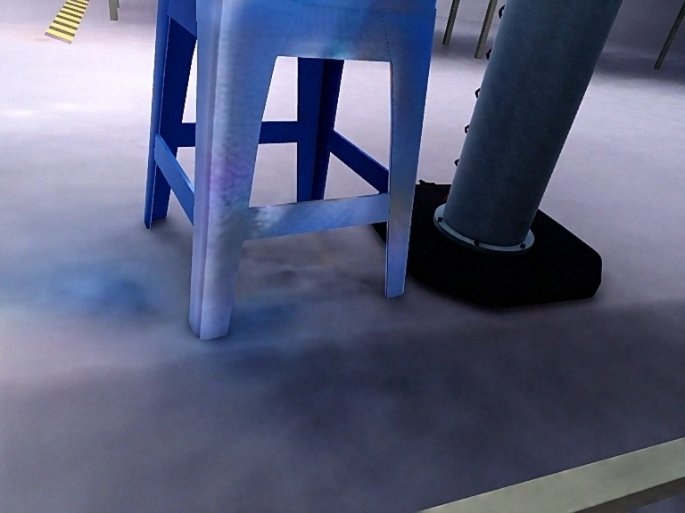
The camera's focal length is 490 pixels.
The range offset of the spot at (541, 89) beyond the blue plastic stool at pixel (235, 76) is 27.0 cm.
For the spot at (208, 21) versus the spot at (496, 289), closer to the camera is the spot at (208, 21).
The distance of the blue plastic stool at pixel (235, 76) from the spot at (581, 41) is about 56.2 cm.
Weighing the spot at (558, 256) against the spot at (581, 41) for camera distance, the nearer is the spot at (581, 41).
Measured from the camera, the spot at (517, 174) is 89.2 cm away.
